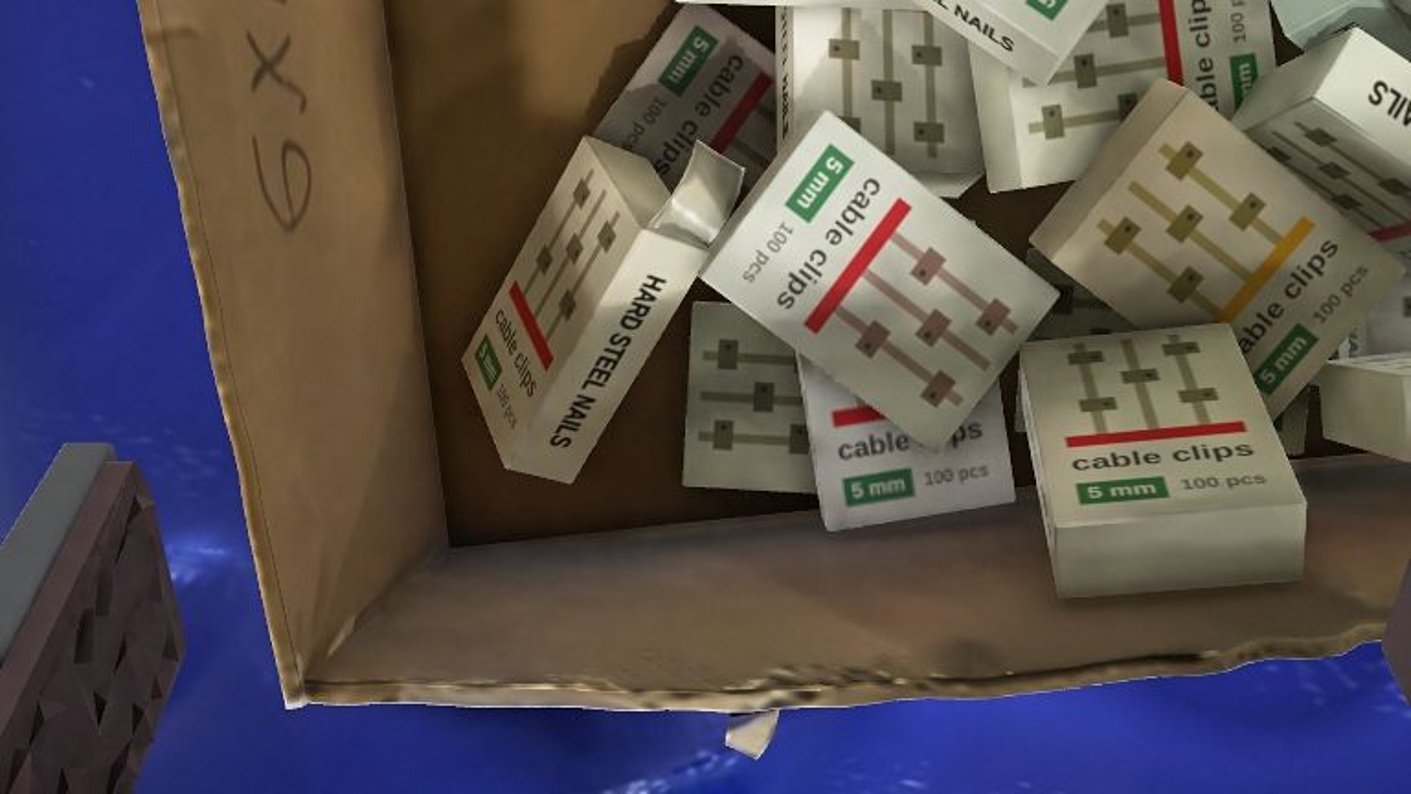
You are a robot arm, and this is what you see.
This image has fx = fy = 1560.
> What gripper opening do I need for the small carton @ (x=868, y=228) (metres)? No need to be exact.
0.06 metres
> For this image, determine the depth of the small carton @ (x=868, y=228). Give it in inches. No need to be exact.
18 inches
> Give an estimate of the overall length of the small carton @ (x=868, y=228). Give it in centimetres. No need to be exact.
9 centimetres
